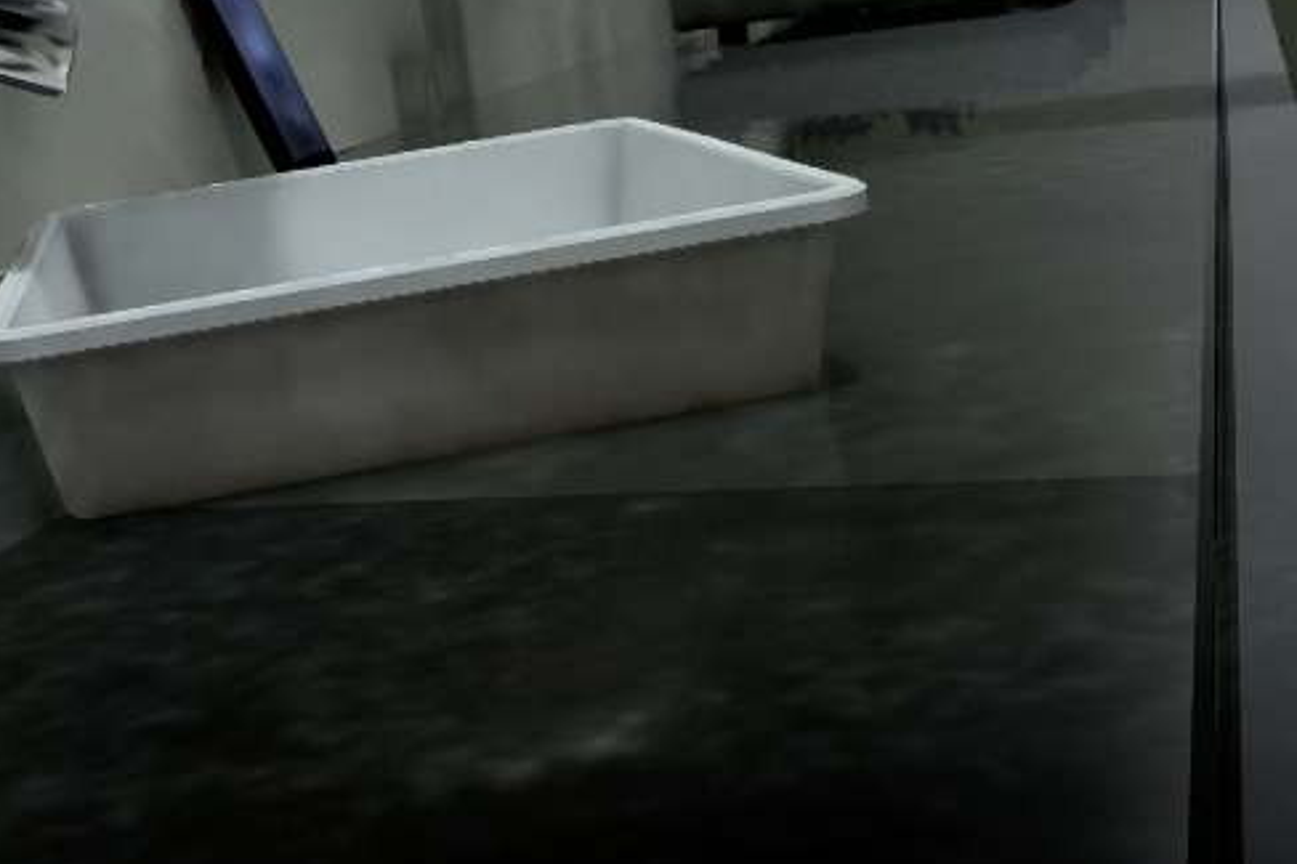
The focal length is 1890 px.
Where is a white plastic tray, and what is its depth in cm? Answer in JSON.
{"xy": [123, 362], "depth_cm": 48.7}
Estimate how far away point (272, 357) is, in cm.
49.3
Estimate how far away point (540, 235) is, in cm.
76.7
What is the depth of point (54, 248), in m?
0.686
